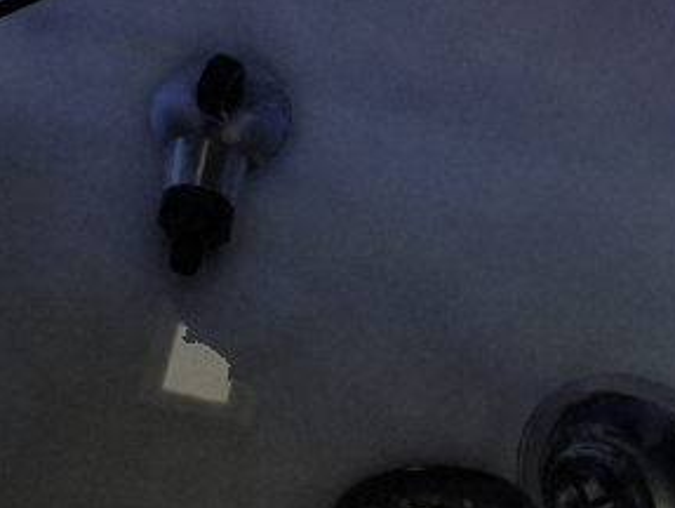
Question: Please report the distance between the lens and the small silver black cap @ (196, 231). (Unit: mm) Answer in a sentence.
Answer: The depth of the small silver black cap @ (196, 231) is 354 millimetres.

Question: Which of pixel (652, 323) and pixel (271, 436) is at the greater distance from the camera? Answer in a sentence.
Answer: In this photo, of pixel (652, 323) and pixel (271, 436), the more distant one is pixel (652, 323).

Question: What's nearer the camera in this picture, pixel (429, 163) or pixel (182, 304)? Answer in a sentence.
Answer: Between pixel (429, 163) and pixel (182, 304), the one closer to the camera is pixel (182, 304).

Question: At what distance from the camera does pixel (41, 83) appear (mm)? Answer in a sentence.
Answer: The camera is separated from pixel (41, 83) by 404 millimetres.

Question: Distance of pixel (473, 189) from the lens (mm)? Answer in a sentence.
Answer: Looking through the camera, pixel (473, 189) is about 421 millimetres away.

Question: Estimate depth: pixel (459, 59). (Unit: mm) Answer in a sentence.
Answer: From the lens, pixel (459, 59) is about 423 millimetres away.

Question: How far apart, point to point, are pixel (271, 436) and pixel (429, 163) (mm)? Answer in a sentence.
Answer: The distance separating pixel (271, 436) and pixel (429, 163) is roughly 170 millimetres.

